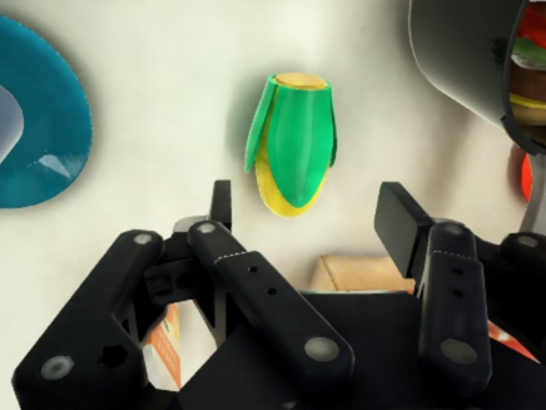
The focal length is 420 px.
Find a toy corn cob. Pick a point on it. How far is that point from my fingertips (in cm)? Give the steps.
Where the fingertips would meet: at (302, 197), depth ≈ 17.4 cm
Toy corn cob: at (284, 120), depth ≈ 19.7 cm
Forward = object depth - fingertip depth = 19.7 - 17.4 = 2.3 cm
Right of the fingertips ≈ -0.4 cm
Down from the fingertips ≈ -3.7 cm
Distance = √(forward² + right² + down²) = √(2.3² + (-0.4)² + (-3.7)²) = 4.4 cm
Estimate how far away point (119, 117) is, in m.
0.223
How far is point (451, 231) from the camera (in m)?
0.123
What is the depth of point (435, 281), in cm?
9.6
